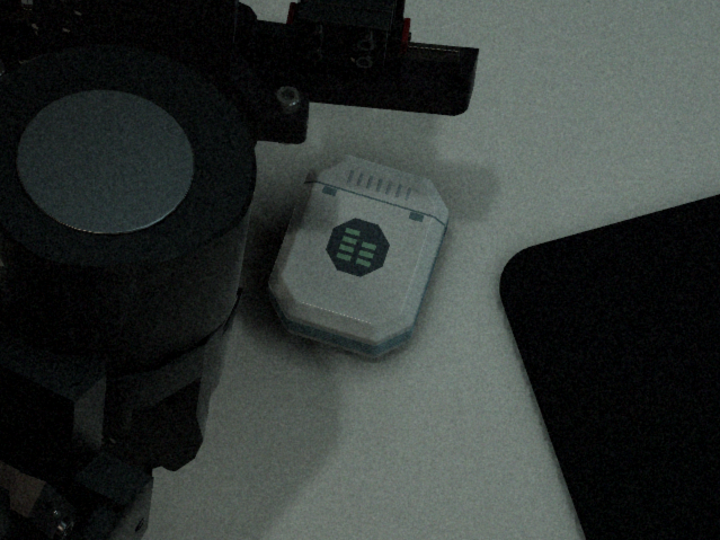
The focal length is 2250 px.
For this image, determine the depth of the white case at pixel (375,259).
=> 66.2 cm
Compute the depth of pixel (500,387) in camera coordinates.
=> 67.2 cm
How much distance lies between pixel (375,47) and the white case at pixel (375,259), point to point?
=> 9.5 cm
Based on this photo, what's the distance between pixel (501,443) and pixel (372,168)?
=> 9.0 cm
